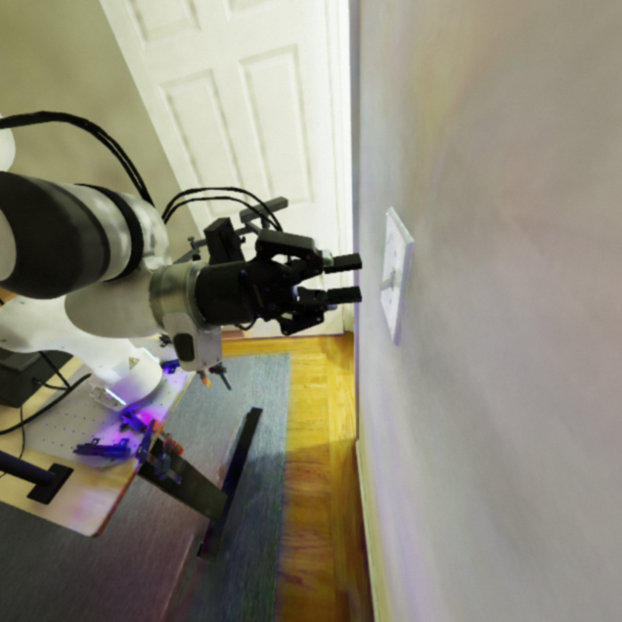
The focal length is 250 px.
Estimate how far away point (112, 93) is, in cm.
119.6
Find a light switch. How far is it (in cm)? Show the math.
Position in the image: (394, 298)
Endpoints: (392, 341), (400, 222)
Span in pixels = √((400 - 392)² + (341 - 222)²) = 119 px
Actual span ≈ 12.6 cm
Distance from the camera = focal length · actual span / span in pixels = 250 · 12.6 / 119 = 26.5 cm
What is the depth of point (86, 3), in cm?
101.1
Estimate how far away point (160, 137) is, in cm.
118.5
